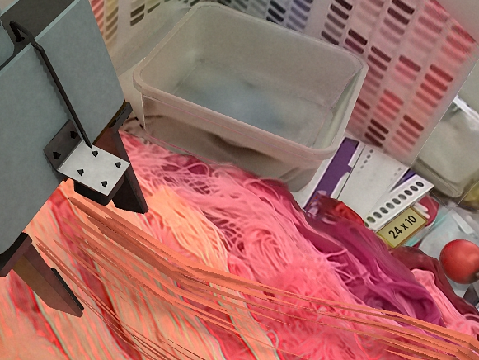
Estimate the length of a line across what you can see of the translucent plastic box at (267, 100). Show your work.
Physical span: about 25.2 cm
Endpoints: (147, 55), (344, 130)
Span in the image = sqrt((344 - 147)^2 + (130 - 55)^2) = 211 px
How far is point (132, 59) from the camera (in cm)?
83.9
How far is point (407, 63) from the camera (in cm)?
69.2
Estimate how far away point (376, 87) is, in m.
0.748
